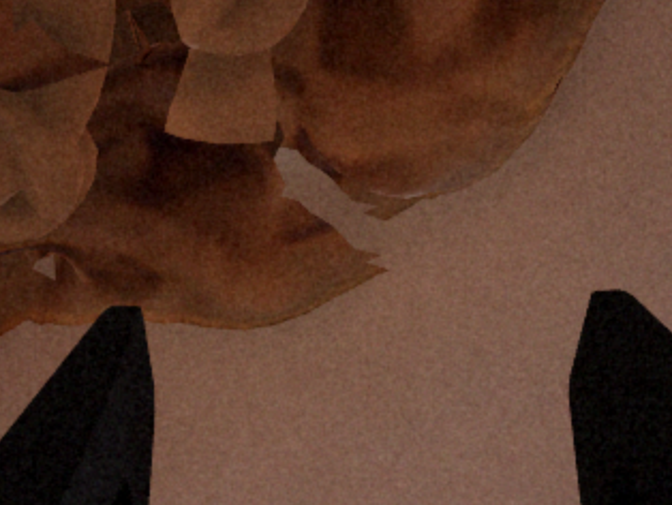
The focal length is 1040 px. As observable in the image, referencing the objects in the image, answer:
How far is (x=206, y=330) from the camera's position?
0.233m

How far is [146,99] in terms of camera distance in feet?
0.688

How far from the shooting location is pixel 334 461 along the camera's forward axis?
19.7 cm

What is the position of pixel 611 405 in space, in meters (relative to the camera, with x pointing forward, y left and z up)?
(0.087, -0.023, -0.012)

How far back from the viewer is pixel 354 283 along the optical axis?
0.719 ft

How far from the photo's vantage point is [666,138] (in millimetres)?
166

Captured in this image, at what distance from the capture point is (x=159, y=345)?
0.234m

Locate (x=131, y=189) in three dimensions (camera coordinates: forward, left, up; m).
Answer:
(0.224, 0.044, 0.014)

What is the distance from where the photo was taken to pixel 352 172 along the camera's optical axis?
0.626 ft

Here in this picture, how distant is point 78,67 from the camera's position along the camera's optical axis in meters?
0.171

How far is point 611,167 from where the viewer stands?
0.582ft
